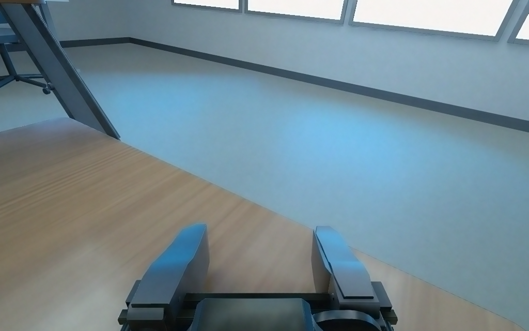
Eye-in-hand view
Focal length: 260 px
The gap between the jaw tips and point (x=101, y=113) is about 218 mm.
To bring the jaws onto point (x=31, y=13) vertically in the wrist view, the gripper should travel 109 mm up.
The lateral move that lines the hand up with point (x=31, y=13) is 216 mm left.
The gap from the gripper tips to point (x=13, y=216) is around 160 mm.
